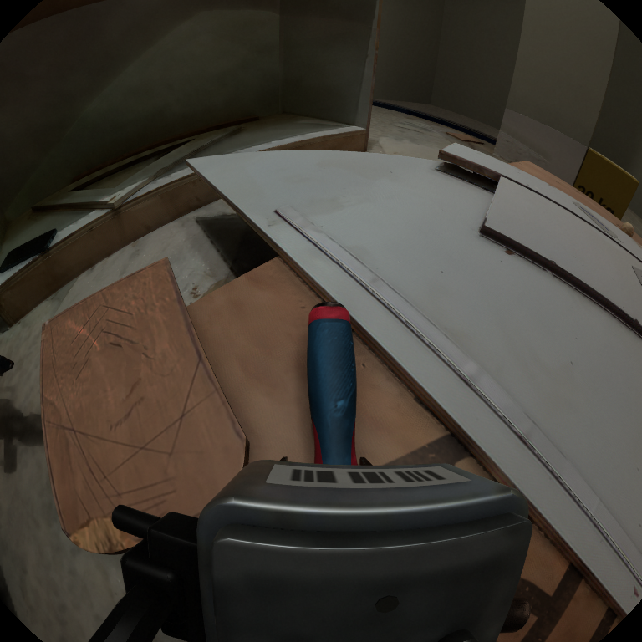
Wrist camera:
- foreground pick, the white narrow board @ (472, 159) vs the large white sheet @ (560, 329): large white sheet
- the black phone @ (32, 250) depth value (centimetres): 38
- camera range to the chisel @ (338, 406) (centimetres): 18
